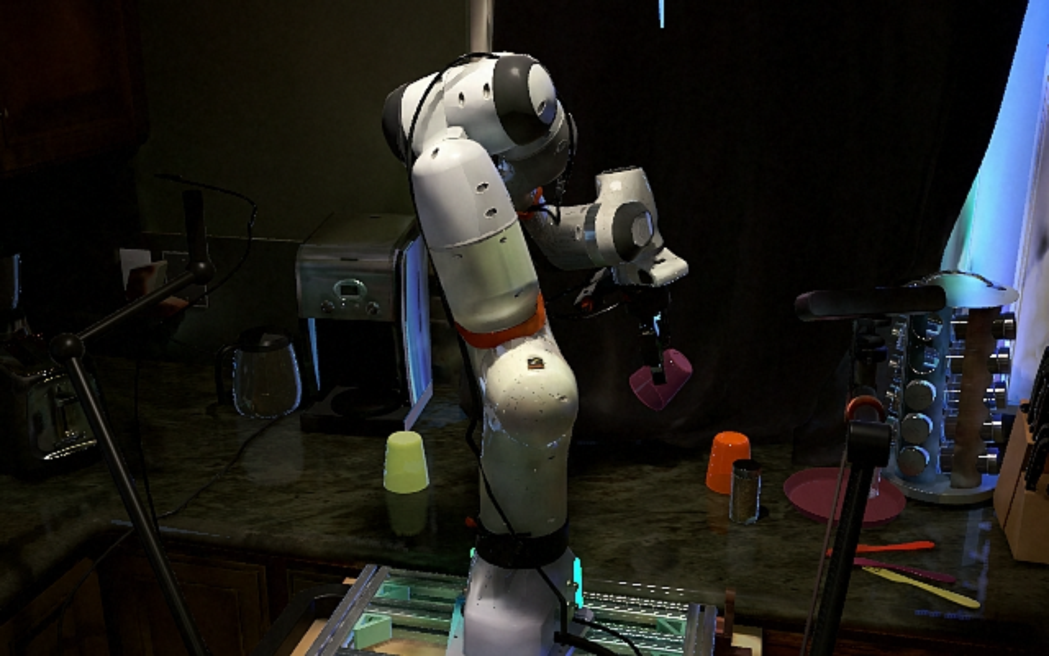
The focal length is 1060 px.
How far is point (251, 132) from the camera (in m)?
2.122
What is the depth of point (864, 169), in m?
1.838
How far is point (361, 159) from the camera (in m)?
2.085
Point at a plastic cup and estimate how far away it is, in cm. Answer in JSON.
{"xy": [648, 392], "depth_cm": 173.1}
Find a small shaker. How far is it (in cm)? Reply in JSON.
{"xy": [738, 505], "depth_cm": 163.4}
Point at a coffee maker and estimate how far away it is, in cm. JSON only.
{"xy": [372, 363], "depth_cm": 207.5}
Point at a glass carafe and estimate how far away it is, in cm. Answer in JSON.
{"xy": [256, 363], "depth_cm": 198.6}
